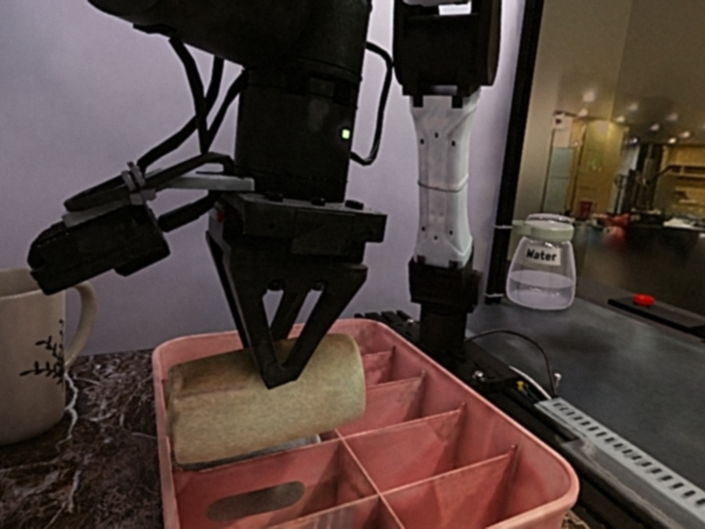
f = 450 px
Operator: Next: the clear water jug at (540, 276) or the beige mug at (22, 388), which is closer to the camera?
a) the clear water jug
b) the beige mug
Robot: b)
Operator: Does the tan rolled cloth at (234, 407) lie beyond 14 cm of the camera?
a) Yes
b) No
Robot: a)
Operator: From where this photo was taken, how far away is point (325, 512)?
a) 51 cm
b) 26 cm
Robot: b)
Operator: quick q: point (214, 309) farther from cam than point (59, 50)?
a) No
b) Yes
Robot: b)
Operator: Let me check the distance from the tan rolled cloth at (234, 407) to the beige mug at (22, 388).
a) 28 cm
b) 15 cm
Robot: a)
